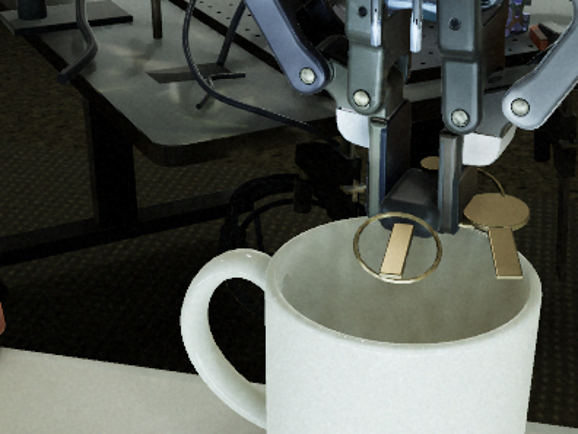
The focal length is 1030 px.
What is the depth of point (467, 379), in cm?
31.0
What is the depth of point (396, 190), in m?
0.337
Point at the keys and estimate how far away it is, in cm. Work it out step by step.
Position in the image: (418, 205)
Opposite edges: (365, 221), (440, 219)
Size in pixels = √((440 − 365)² + (221 − 219)²) = 75 px
Real size ≈ 2.5 cm
Depth = focal length × real size / size in pixels = 1030 × 2.5 / 75 = 34.3 cm
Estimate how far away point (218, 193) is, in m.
2.233
